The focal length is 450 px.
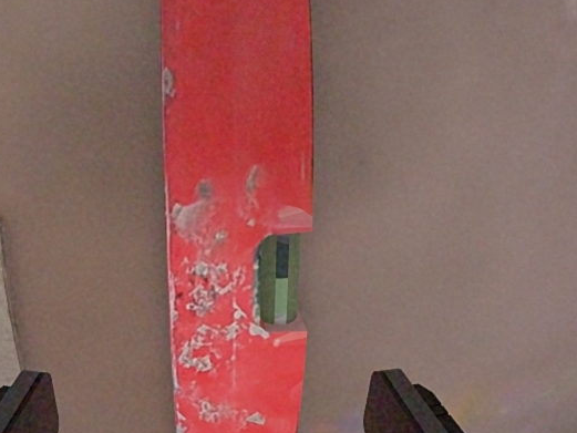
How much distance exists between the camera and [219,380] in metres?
0.19

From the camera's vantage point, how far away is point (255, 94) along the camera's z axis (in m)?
0.17

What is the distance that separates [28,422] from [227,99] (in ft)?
0.43

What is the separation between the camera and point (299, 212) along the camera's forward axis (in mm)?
181

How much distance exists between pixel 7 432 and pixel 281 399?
0.15 m

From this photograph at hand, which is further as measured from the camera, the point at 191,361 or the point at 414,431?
the point at 191,361

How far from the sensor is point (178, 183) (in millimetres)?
170

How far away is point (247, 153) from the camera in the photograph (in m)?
0.17

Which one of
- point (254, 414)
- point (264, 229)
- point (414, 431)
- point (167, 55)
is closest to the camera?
point (414, 431)

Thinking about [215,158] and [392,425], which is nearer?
[392,425]

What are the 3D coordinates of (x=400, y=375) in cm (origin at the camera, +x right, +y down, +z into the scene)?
(3.0, 4.2, 11.1)

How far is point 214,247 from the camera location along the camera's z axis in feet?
0.59

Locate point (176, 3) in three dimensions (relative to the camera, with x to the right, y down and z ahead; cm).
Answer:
(-4.1, -8.1, 15.3)

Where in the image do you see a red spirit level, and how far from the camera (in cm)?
(240, 432), 20.4 cm

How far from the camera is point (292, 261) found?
0.19 metres

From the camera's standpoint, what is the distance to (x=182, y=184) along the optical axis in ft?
0.56

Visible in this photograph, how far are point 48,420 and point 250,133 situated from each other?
0.403 ft

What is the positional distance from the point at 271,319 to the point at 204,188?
0.223 ft
